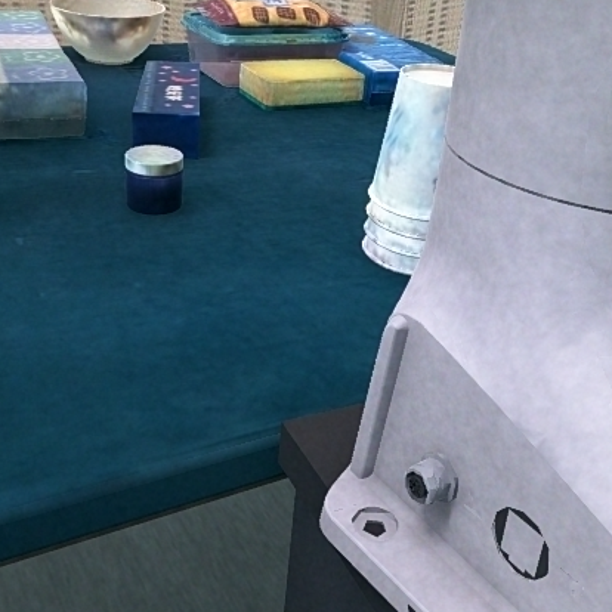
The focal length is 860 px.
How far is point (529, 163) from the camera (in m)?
0.26
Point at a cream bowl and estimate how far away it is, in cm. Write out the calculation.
Position in the image: (117, 22)
Edge pixels: (60, 29), (157, 29)
Apparent span = 157 − 60 = 97 px
Actual span ≈ 9.8 cm
Depth = focal length × actual span ÷ apparent span = 860 × 9.8 ÷ 97 = 86.9 cm
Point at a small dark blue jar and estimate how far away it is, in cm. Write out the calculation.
Position in the image: (160, 194)
Edge pixels: (125, 191), (183, 191)
Apparent span = 183 − 125 = 58 px
Actual span ≈ 3.8 cm
Depth = focal length × actual span ÷ apparent span = 860 × 3.8 ÷ 58 = 56.3 cm
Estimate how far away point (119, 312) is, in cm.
47.0
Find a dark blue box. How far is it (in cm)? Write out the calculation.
Position in the image: (167, 92)
Edge pixels: (133, 110), (199, 110)
Apparent span = 199 − 133 = 66 px
Actual span ≈ 5.1 cm
Depth = focal length × actual span ÷ apparent span = 860 × 5.1 ÷ 66 = 66.5 cm
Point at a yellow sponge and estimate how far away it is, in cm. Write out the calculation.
Position in the image: (280, 92)
Edge pixels: (239, 87), (363, 82)
Apparent span = √((363 − 239)² + (87 − 82)²) = 124 px
Actual span ≈ 12.4 cm
Depth = focal length × actual span ÷ apparent span = 860 × 12.4 ÷ 124 = 86.0 cm
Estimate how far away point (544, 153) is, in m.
0.25
